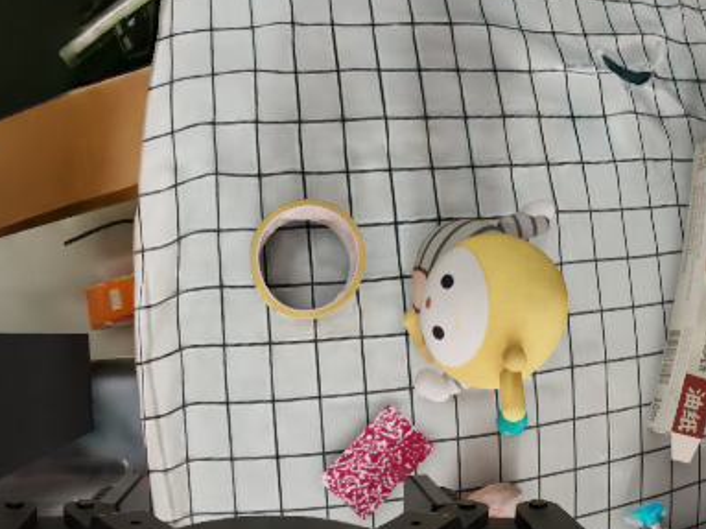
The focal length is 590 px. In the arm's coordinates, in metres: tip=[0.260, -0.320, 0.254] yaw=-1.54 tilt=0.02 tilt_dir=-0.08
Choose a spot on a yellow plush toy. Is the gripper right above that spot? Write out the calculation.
Yellow plush toy: pixel (500, 284)
Spot straight below the gripper: (276, 402)
Gap right in the picture ≈ 0.136 m
Gap up in the picture ≈ 0.084 m
Picture right, in the arm's axes = (cos(yaw), sin(yaw)) = (cos(-1.54), sin(-1.54)) = (0.031, -1.000)
Picture up, in the arm's axes = (-sin(yaw), cos(yaw)) = (1.000, 0.031)
Move = gap right * picture right + gap up * picture up = 0.136 * (0.031, -1.000) + 0.084 * (1.000, 0.031) = (0.088, -0.133) m
Target = tip + move = (0.260, -0.320) + (0.088, -0.133) = (0.348, -0.453) m
Length of the move = sqrt(0.088^2 + (-0.133)^2) = 0.159 m
Lined up (within 0.02 m)? 0.159 >= 0.02, so no
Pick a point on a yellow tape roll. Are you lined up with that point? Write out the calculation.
Yellow tape roll: pixel (341, 220)
Spot straight below the gripper: (276, 402)
Gap right in the picture ≈ 0.048 m
Gap up in the picture ≈ 0.142 m
Picture right, in the arm's axes = (cos(yaw), sin(yaw)) = (cos(-1.54), sin(-1.54)) = (0.031, -1.000)
Picture up, in the arm's axes = (-sin(yaw), cos(yaw)) = (1.000, 0.031)
Move = gap right * picture right + gap up * picture up = 0.048 * (0.031, -1.000) + 0.142 * (1.000, 0.031) = (0.143, -0.044) m
Target = tip + move = (0.260, -0.320) + (0.143, -0.044) = (0.403, -0.364) m
Length of the move = sqrt(0.143^2 + (-0.044)^2) = 0.150 m
Lined up (within 0.02 m)? 0.150 >= 0.02, so no
